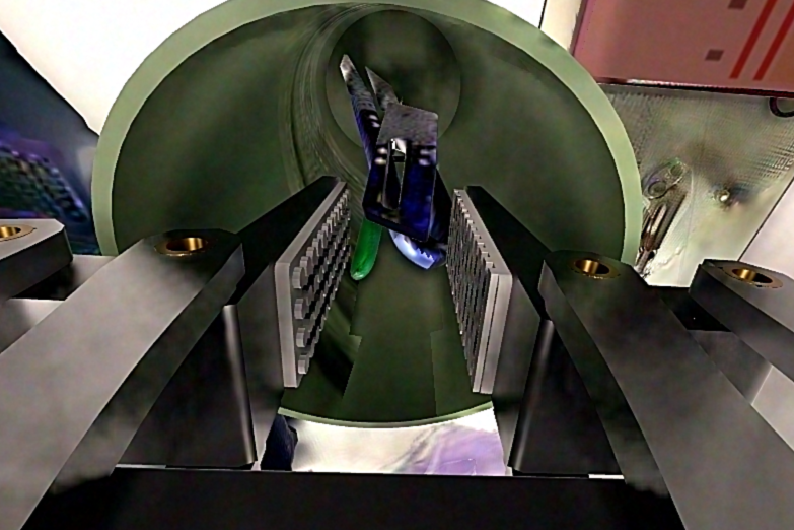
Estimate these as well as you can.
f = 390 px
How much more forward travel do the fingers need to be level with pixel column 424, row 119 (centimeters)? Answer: Roughly 6 centimeters.
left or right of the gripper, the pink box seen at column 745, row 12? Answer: Should be right.
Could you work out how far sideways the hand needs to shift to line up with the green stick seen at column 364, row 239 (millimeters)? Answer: I'd say 13 millimeters left.
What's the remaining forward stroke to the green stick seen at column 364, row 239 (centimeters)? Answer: About 2 centimeters.
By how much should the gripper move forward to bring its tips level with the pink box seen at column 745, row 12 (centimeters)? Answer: Estimated 11 centimeters.
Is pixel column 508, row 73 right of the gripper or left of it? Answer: Right.
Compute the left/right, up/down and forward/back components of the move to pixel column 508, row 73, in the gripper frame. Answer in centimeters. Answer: Go 3 centimeters right, 4 centimeters up and 1 centimeter forward.
